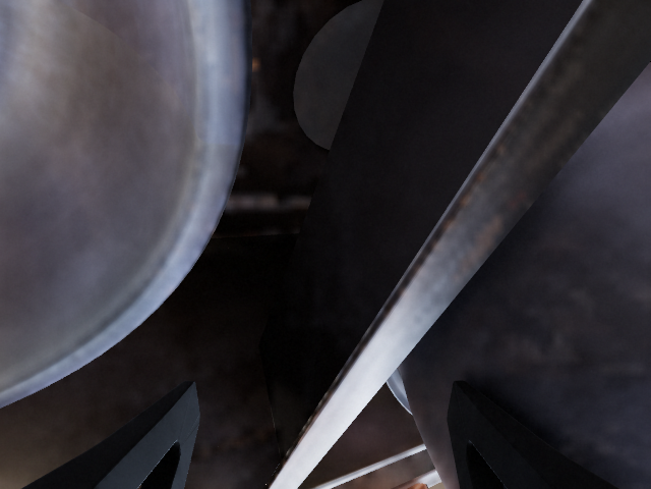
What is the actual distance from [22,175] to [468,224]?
0.756 feet

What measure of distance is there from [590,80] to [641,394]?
54 mm

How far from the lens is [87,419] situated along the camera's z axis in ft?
0.750

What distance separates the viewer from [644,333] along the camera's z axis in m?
0.072

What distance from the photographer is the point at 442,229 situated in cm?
7.8

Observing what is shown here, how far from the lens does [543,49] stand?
0.077 meters

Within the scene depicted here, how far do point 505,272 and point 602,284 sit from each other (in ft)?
0.070

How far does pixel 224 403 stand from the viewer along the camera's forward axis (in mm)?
258

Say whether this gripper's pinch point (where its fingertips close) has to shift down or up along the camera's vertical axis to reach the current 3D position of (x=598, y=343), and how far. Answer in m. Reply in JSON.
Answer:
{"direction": "up", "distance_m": 0.023}

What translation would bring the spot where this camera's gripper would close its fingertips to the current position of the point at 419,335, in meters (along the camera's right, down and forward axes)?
(0.027, -0.017, 0.002)

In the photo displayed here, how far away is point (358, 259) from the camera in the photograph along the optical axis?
0.140 metres

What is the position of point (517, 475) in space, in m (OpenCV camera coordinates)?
(0.034, 0.041, 0.072)

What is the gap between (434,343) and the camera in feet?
0.391

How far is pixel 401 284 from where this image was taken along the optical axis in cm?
9.0

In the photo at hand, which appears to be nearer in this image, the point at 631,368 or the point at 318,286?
the point at 631,368

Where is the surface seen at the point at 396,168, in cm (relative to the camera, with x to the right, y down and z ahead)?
(2.1, -2.3, 12.0)

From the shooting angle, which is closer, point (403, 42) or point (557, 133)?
point (557, 133)

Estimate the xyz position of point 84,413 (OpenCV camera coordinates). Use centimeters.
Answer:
(-13.7, 9.6, 23.0)

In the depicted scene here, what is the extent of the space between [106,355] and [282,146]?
0.603ft

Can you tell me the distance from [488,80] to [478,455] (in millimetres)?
86

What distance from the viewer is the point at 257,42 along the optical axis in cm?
23.8

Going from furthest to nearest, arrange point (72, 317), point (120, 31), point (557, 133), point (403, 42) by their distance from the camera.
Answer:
1. point (72, 317)
2. point (120, 31)
3. point (403, 42)
4. point (557, 133)

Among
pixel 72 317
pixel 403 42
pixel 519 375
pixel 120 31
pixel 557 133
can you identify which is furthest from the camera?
pixel 72 317

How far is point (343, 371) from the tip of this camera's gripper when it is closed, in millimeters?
10

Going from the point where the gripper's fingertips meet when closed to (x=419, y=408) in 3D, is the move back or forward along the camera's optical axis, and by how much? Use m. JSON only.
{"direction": "forward", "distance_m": 0.026}

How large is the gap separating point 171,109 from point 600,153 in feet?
0.457

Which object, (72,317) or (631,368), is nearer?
(631,368)
